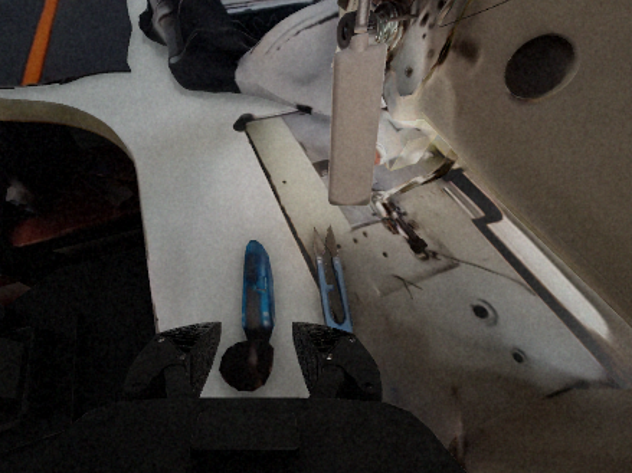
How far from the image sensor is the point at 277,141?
331 mm

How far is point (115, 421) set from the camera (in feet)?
0.179

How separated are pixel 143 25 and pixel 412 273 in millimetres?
582

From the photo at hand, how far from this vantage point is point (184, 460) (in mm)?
49

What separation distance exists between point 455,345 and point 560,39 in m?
0.202

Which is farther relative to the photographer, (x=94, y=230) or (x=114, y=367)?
(x=94, y=230)

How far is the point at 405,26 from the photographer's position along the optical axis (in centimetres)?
15.5

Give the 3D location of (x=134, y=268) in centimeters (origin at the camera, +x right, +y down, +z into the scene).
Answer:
(-54.2, 8.9, 70.1)

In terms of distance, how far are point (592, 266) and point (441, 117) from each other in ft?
0.308

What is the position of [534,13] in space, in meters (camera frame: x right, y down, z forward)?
(0.076, -0.084, 0.119)

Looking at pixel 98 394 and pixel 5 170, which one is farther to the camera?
pixel 5 170

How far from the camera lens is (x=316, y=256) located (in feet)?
0.835

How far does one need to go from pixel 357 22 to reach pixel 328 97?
246 millimetres

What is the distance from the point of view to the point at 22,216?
25.47 inches

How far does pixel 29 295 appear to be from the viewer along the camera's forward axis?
1.970 feet

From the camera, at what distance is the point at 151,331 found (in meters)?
0.636

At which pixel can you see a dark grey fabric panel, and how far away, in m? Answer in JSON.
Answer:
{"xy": [65, 43], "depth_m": 0.366}

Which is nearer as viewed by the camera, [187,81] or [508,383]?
[508,383]
